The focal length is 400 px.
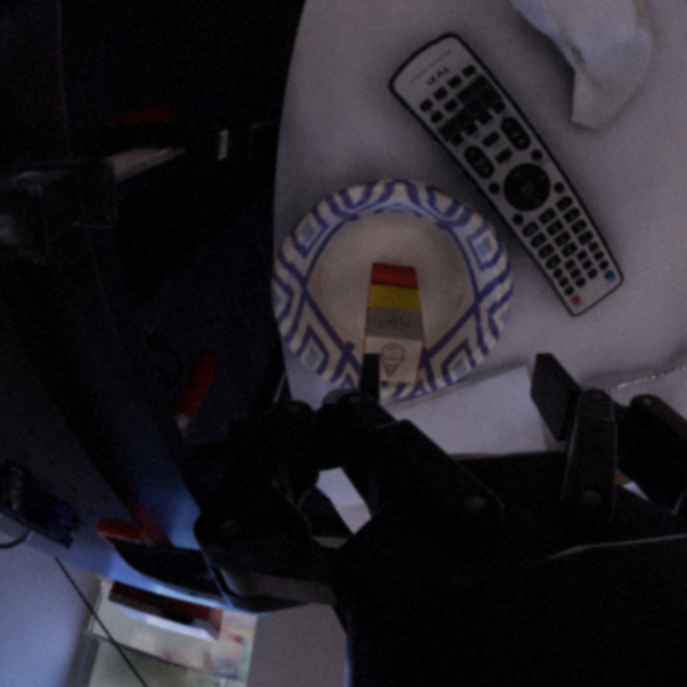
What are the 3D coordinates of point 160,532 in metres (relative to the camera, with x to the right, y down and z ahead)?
(-0.124, 0.124, 0.228)

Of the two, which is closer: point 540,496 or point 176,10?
point 540,496

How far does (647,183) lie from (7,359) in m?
0.384

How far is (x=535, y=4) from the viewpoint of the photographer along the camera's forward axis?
0.429 feet

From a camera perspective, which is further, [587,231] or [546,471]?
[587,231]

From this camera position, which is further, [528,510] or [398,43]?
[398,43]

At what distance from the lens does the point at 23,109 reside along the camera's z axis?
0.086 meters

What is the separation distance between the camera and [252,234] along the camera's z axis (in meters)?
1.050

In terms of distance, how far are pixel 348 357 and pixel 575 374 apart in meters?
0.197

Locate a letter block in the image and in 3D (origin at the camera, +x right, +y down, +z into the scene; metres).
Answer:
[392, 338], at (0.024, -0.002, 0.193)

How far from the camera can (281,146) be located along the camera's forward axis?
0.227m

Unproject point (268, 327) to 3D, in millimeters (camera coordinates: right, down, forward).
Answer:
(-230, -50, 1222)

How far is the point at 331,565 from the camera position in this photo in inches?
2.85

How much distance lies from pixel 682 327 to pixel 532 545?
333mm

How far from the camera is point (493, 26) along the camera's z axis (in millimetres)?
169

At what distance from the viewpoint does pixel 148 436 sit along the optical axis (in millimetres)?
169

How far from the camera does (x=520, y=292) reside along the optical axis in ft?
0.880

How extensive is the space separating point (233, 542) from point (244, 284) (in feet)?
3.690
